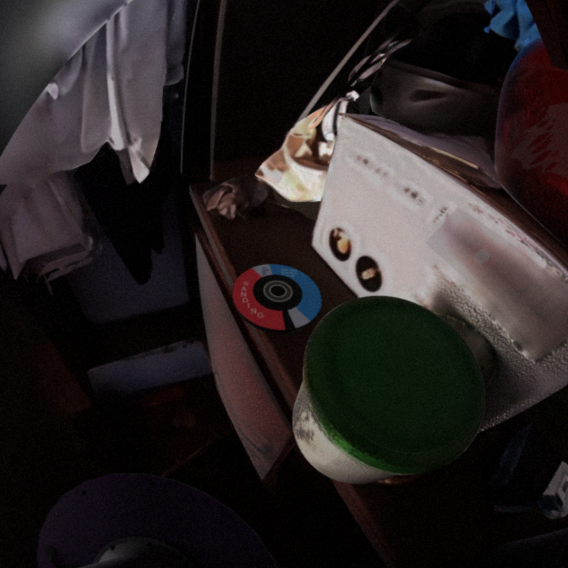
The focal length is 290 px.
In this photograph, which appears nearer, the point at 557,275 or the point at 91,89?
the point at 557,275

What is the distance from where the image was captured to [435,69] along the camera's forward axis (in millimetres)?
225

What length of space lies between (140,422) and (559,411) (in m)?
1.078

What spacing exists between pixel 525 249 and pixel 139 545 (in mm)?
748

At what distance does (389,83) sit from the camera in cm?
27.1

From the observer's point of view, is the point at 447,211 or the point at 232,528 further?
the point at 232,528

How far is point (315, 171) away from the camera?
0.346m

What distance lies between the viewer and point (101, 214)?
501mm

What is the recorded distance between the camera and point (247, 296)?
0.285 metres

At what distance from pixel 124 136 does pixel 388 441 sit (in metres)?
0.440

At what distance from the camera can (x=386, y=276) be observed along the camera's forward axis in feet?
0.874

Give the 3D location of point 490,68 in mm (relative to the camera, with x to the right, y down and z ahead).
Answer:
(208, -217, 181)

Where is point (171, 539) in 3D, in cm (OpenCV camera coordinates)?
(-23.9, 53.3, 40.7)

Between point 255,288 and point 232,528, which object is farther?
point 232,528

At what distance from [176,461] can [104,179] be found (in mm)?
810

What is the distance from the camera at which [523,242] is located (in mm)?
139

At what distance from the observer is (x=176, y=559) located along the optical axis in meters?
0.366
